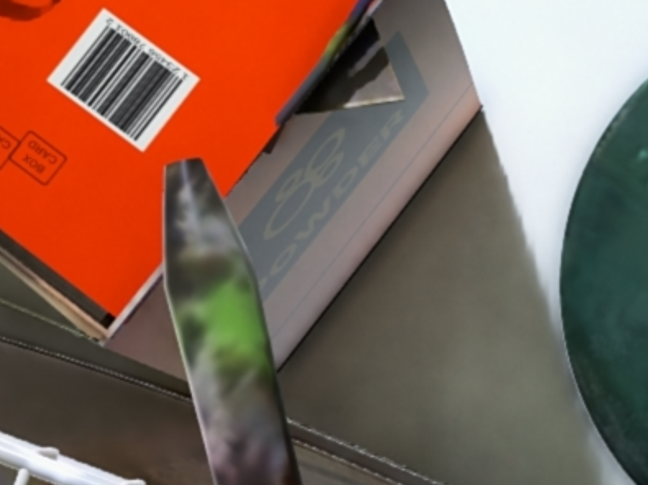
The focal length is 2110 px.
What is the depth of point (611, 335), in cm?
88.5
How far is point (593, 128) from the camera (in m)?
0.914
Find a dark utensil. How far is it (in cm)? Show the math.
Position in the image: (246, 426)
Edges: (187, 377), (273, 358)
Span in pixels = sqrt((273 - 187)^2 + (377 - 358)^2) = 88 px
True span ≈ 2.3 cm
Depth = focal length * true span / span in pixels = 2110 * 2.3 / 88 = 55.1 cm
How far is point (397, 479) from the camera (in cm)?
88.1
